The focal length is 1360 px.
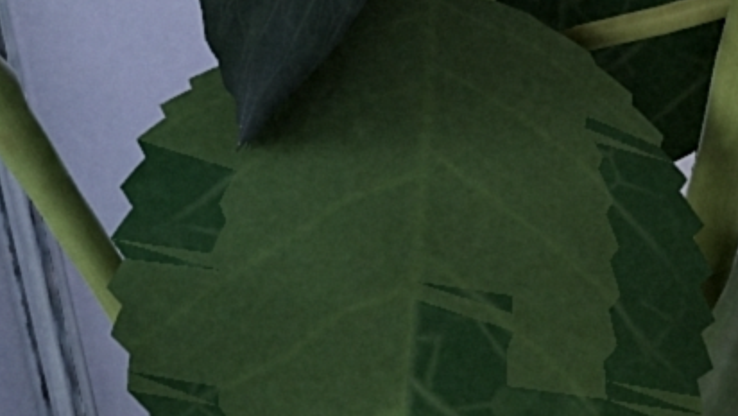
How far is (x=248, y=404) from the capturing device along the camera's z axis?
0.067 m

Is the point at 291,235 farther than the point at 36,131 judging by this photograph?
No

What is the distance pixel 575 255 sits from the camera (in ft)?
0.241

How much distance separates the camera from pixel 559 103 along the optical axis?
3.15 inches

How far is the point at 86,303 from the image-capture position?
0.887 metres

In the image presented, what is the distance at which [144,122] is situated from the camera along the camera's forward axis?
2.516 feet

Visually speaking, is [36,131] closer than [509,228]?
No

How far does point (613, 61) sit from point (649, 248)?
0.047 metres

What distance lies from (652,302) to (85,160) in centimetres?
77.0

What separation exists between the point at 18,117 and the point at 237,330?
0.104ft

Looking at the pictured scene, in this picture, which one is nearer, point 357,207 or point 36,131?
point 357,207

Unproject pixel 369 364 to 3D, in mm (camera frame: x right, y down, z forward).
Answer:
(0, 8, 69)

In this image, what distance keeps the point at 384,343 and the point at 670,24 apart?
33 mm

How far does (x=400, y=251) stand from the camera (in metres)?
0.072

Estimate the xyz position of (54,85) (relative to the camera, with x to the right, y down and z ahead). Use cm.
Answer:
(-18.9, -7.4, 80.6)

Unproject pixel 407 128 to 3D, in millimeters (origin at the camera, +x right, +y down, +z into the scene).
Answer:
(2, -5, 77)

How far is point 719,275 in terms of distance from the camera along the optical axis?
0.094 meters

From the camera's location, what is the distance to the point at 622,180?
77 mm

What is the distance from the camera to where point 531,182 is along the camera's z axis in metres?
0.076
